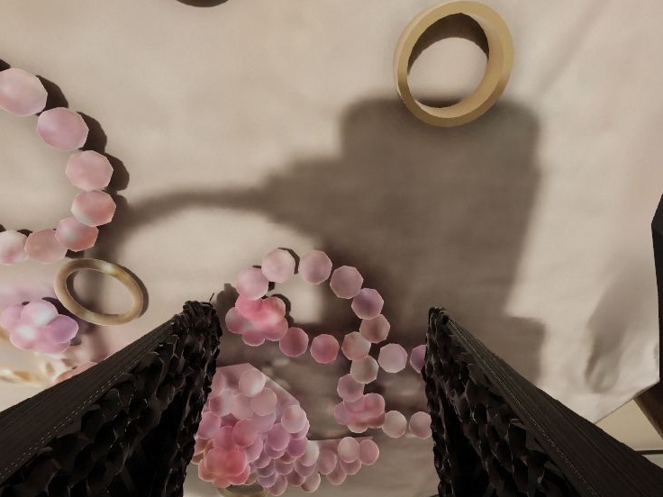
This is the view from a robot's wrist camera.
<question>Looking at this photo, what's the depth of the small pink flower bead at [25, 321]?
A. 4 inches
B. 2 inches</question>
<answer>A. 4 inches</answer>
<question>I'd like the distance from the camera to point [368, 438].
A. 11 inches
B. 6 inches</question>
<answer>B. 6 inches</answer>
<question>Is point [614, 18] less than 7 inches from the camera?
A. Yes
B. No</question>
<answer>A. Yes</answer>
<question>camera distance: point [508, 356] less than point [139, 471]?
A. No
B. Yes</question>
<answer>A. No</answer>
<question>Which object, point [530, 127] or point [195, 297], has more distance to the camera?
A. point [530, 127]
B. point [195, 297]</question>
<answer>B. point [195, 297]</answer>
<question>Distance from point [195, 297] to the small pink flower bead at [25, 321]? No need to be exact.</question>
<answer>2 inches</answer>
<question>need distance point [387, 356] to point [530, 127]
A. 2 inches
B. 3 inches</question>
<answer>B. 3 inches</answer>
